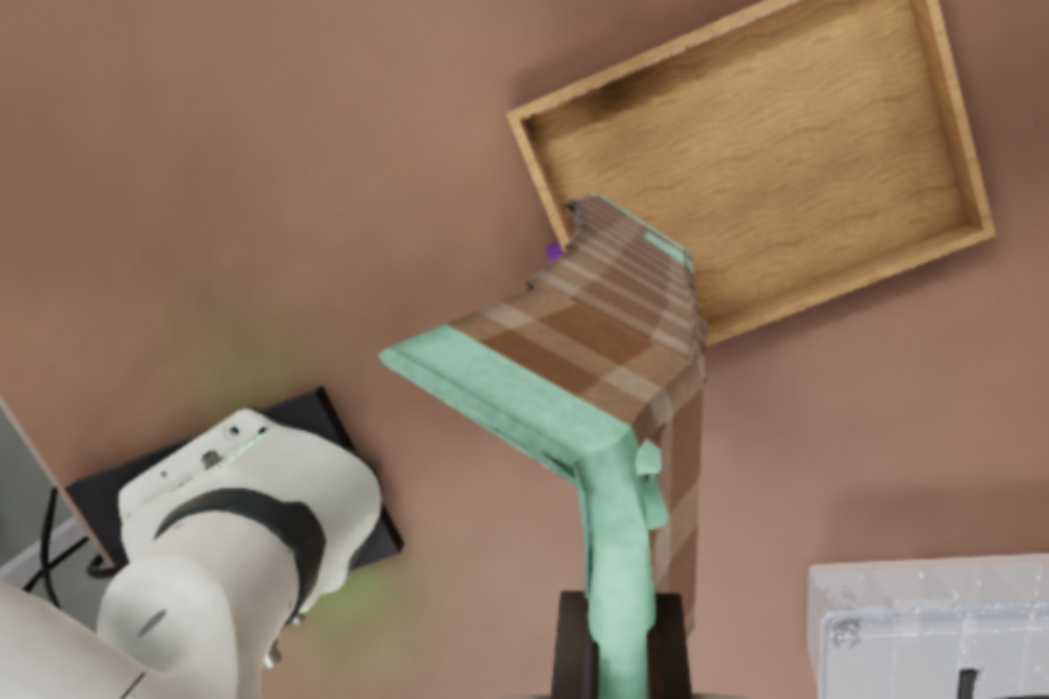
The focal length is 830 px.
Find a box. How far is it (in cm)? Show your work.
Position in the image: (798, 202)
Edges: (557, 237), (959, 83)
Size in the image = √((959 - 557)² + (237 - 83)²) = 430 px
Actual size ≈ 33.0 cm
Distance from the camera = focal length × actual size / size in the image = 830 × 33.0 / 430 = 63.7 cm
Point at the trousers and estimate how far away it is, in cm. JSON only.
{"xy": [597, 325], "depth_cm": 23.3}
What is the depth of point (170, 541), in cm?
56.8
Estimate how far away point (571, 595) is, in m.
0.161
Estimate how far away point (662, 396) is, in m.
0.197
